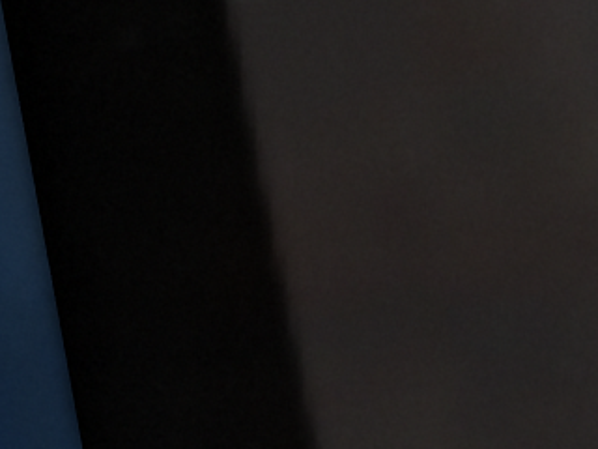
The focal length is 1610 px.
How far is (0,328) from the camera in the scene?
13.2 cm

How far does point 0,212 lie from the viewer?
0.142 metres

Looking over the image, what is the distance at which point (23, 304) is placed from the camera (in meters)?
0.143

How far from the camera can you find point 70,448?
149 millimetres

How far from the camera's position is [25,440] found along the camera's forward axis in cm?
13.2

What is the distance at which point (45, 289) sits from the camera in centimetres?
15.3
